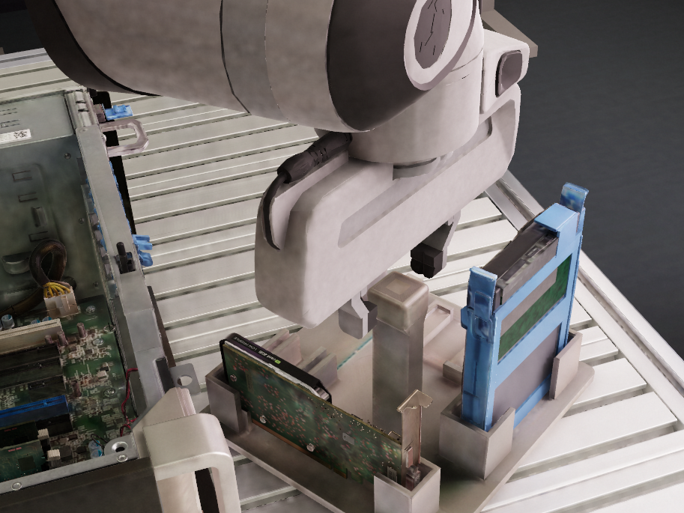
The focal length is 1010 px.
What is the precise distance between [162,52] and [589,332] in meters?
0.50

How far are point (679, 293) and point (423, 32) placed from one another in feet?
6.18

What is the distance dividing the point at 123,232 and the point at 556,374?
0.32 meters

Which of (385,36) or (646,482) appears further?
(646,482)

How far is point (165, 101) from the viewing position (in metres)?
1.13

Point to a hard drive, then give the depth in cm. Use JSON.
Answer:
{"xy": [508, 344], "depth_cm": 63.8}

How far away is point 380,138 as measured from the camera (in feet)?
1.63

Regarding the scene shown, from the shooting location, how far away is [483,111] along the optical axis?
20.80 inches

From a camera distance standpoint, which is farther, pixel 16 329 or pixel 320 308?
pixel 16 329

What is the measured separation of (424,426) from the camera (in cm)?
71.2

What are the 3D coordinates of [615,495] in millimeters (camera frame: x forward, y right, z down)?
(679, 185, 161)

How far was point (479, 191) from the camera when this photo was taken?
0.61m

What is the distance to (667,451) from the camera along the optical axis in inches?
27.38

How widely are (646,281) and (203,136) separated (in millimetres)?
1381

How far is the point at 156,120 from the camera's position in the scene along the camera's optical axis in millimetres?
1095

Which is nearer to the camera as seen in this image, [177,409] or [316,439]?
[177,409]

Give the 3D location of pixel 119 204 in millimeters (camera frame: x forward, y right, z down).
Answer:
(650, -143, -33)

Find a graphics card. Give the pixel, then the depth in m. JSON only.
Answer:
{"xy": [303, 425], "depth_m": 0.666}

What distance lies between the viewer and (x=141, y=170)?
1.01 meters
